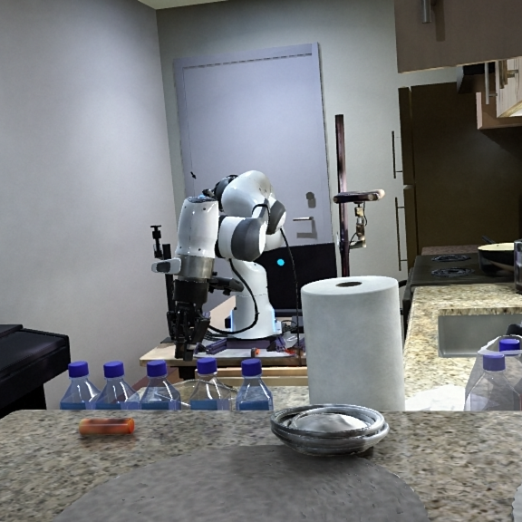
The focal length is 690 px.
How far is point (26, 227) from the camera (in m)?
3.117
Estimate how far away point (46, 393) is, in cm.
321.4
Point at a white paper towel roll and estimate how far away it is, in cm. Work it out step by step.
Pixel: (338, 338)
Edge pixels: (305, 348), (402, 341)
Size in pixels = √((402 - 305)² + (348 - 341)²) = 97 px
Actual size ≈ 14.4 cm
Depth = focal length × actual size / size in pixels = 690 × 14.4 / 97 = 102.4 cm
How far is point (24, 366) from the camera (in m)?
2.381
